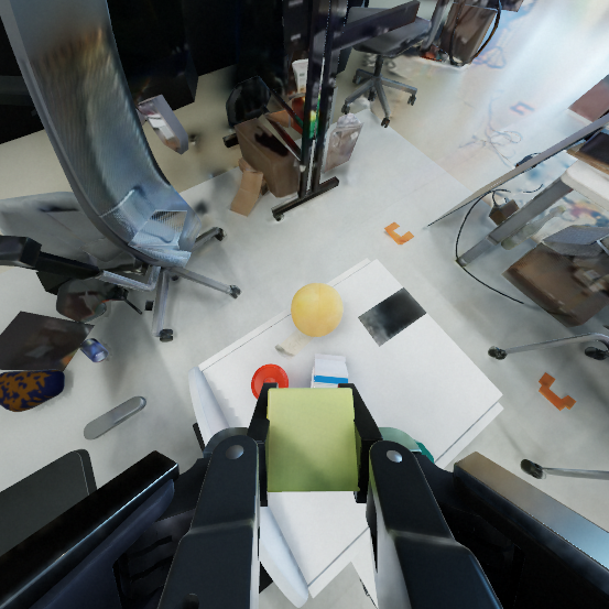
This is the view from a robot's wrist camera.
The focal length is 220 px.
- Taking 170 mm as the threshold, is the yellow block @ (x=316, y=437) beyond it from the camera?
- nope
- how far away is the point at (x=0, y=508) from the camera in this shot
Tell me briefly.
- Maybe 322 mm.
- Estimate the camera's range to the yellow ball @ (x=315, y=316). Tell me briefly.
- Roughly 254 mm.
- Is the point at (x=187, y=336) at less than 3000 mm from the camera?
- yep
